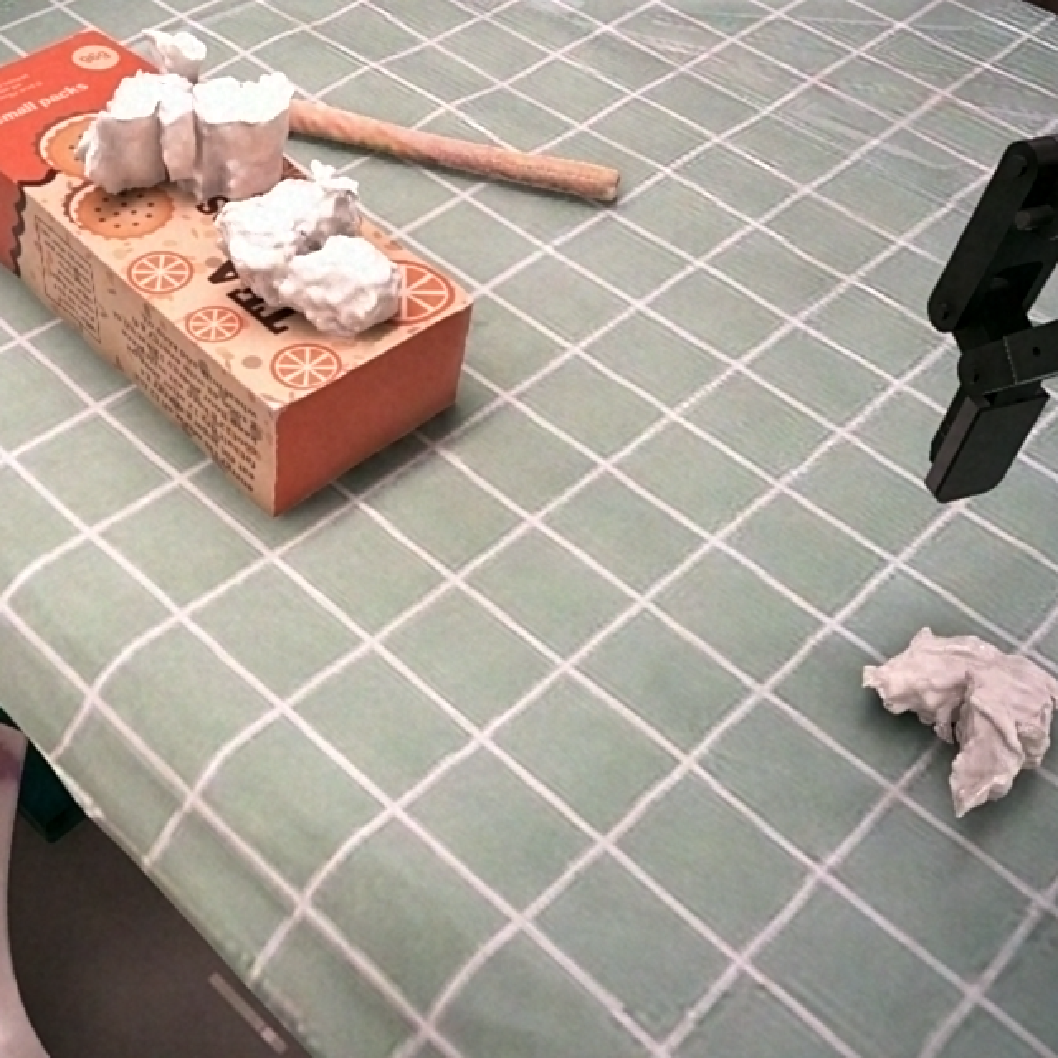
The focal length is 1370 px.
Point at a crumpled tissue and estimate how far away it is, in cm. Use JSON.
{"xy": [233, 129], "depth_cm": 47.6}
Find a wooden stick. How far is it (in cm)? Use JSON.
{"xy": [452, 152], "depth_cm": 58.8}
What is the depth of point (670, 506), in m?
0.474
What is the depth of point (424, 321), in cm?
45.4
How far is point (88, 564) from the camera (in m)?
0.445
